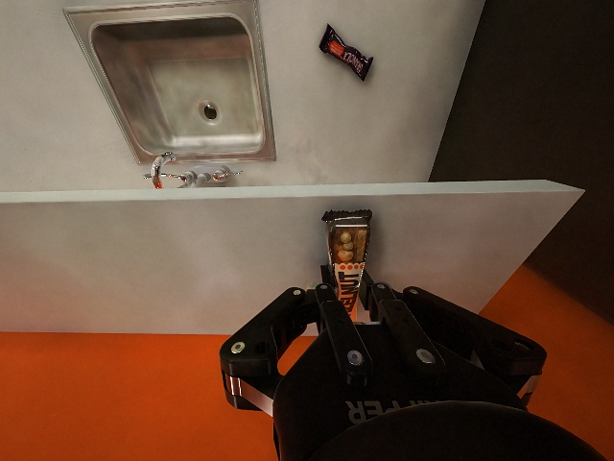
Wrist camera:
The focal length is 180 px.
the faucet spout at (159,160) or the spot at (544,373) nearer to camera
The spot at (544,373).
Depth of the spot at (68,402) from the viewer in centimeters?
19.5 cm.
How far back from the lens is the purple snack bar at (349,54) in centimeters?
45.3 cm.
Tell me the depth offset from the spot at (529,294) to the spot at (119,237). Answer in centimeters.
-13.3 cm.
